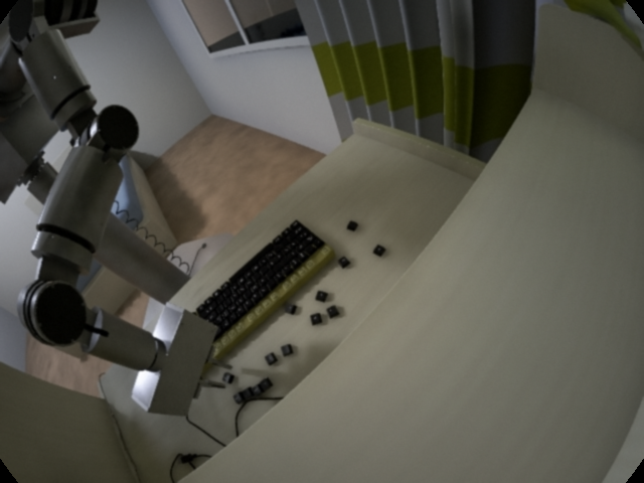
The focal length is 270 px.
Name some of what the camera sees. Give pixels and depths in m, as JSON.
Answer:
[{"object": "keyboard", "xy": [252, 283], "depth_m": 0.483}]

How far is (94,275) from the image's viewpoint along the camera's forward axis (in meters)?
1.442

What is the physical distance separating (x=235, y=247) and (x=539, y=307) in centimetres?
56.1

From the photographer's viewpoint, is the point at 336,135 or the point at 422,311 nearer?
the point at 422,311

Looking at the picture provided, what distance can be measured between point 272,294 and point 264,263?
7.3 cm

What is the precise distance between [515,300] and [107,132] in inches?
18.11

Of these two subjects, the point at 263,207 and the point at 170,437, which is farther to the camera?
the point at 263,207

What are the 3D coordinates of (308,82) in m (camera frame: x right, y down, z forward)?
(-0.080, -0.933, 1.374)

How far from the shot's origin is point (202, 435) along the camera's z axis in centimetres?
35.5

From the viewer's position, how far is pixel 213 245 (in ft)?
3.799

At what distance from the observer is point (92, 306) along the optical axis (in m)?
1.476

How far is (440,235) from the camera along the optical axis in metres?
0.180

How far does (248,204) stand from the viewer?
1837mm

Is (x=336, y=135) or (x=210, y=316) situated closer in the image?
(x=210, y=316)

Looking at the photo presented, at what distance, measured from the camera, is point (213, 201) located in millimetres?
1995

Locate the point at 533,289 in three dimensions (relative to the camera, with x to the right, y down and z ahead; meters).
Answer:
(0.140, 0.032, 0.136)

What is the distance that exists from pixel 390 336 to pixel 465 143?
0.568m

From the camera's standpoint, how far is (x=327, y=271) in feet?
1.570
